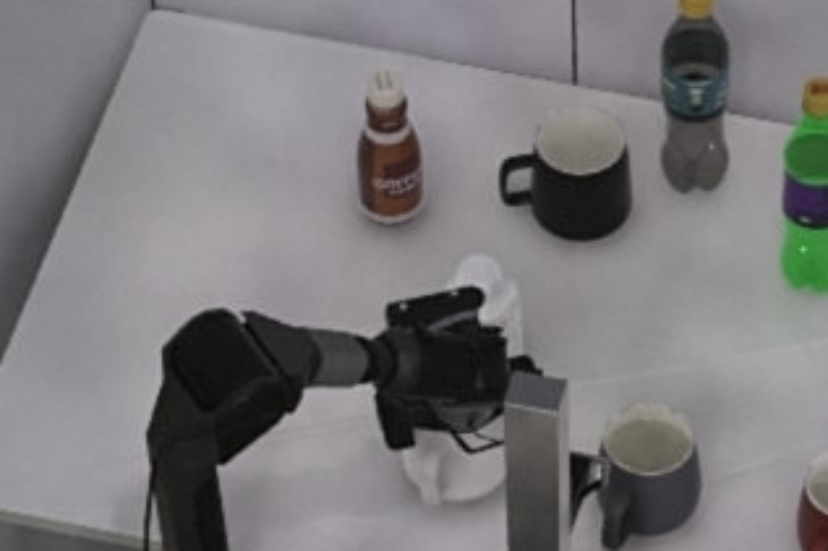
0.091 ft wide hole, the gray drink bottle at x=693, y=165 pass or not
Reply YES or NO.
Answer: NO
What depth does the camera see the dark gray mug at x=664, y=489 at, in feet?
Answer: 15.6
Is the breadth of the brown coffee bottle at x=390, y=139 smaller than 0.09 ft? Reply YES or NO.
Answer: NO
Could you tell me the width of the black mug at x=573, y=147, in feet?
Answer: 0.4
